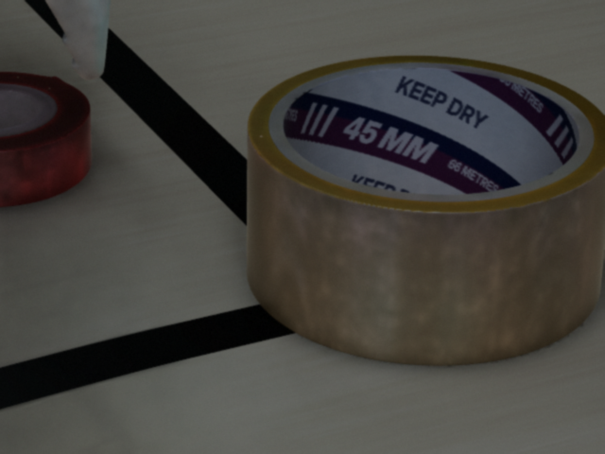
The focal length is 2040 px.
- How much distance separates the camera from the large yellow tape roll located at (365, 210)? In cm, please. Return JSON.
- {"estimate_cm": 48.9}
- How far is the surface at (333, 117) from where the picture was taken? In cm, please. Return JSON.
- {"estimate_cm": 55.7}
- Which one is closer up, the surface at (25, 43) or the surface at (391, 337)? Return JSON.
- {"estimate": "surface at (391, 337)"}
